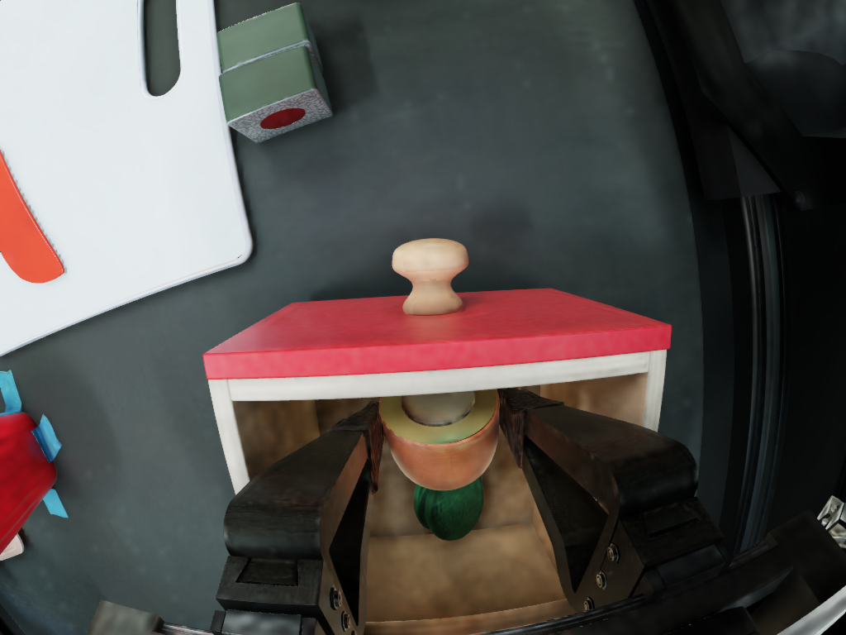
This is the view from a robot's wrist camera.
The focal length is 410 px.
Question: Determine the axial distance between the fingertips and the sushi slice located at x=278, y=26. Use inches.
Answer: roughly 1.9 inches

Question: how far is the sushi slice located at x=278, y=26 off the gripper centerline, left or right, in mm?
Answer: left by 59 millimeters

